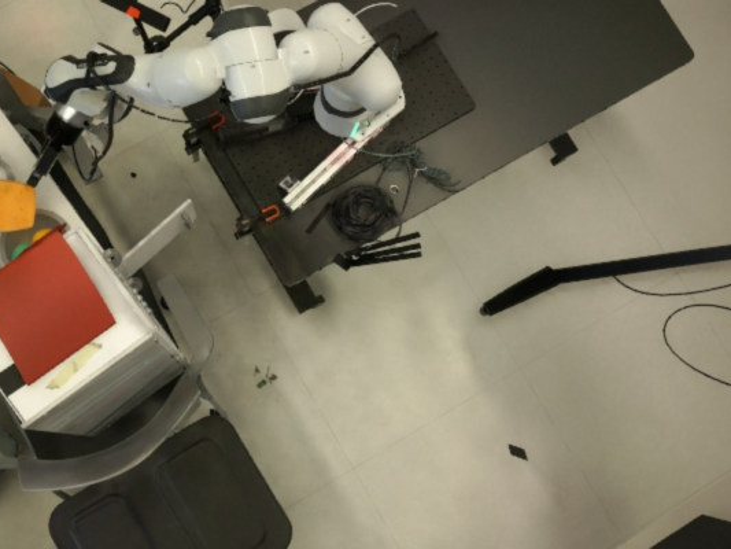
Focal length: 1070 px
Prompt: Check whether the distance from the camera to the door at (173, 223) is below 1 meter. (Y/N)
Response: N

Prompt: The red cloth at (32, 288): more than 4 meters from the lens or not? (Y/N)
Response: N

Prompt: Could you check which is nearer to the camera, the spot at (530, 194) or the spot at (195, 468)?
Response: spot at (195, 468)

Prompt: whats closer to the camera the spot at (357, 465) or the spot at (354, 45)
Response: spot at (354, 45)

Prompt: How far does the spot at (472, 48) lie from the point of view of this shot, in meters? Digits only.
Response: 2.72

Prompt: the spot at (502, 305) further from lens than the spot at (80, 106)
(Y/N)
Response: Y

